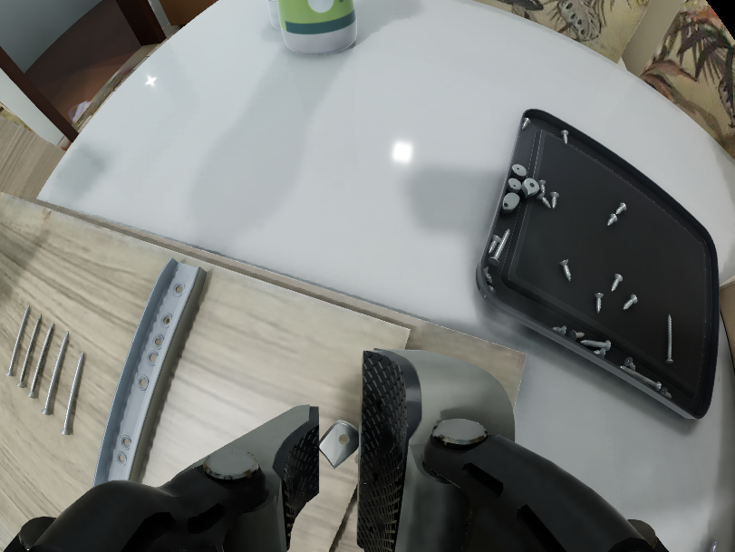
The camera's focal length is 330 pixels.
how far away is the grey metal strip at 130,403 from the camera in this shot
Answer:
approximately 11.4 centimetres
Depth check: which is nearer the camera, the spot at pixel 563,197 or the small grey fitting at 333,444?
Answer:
the small grey fitting at 333,444
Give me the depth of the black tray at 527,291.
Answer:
approximately 16.6 centimetres
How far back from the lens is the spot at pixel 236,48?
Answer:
approximately 25.3 centimetres
